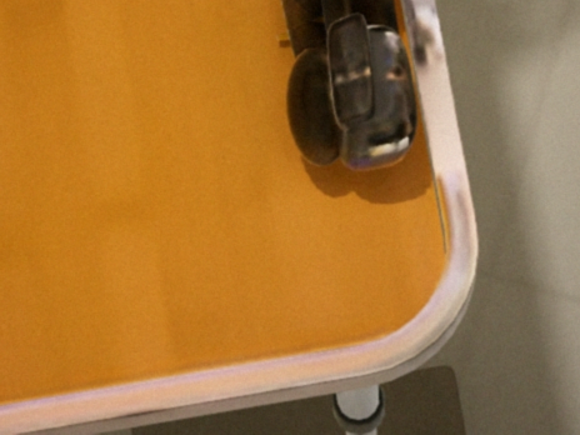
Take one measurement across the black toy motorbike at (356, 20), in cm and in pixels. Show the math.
True size: about 3.9 cm
Edges: (287, 31), (396, 15)
Size in the image = sqrt((396 - 287)^2 + (31 - 15)^2) = 110 px
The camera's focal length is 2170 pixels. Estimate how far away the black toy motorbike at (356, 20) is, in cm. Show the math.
Distance = focal length * true size / size in the image = 2170 * 3.9 / 110 = 76.9 cm
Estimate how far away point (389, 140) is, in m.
0.728
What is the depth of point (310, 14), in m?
0.770
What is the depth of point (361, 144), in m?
0.728
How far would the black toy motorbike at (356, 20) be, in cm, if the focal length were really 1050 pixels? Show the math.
Distance = focal length * true size / size in the image = 1050 * 3.9 / 110 = 37.2 cm
